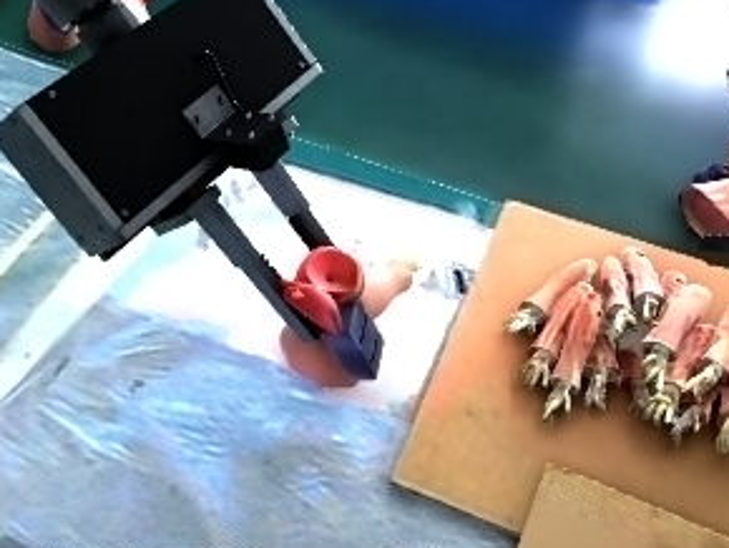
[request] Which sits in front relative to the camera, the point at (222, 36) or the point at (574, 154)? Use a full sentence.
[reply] Comparing the point at (222, 36) and the point at (574, 154), the smaller distance from the camera belongs to the point at (222, 36).
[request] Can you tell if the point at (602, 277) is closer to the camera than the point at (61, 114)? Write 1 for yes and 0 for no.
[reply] 0
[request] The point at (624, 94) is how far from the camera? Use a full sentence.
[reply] The point at (624, 94) lies at roughly 77 cm from the camera.
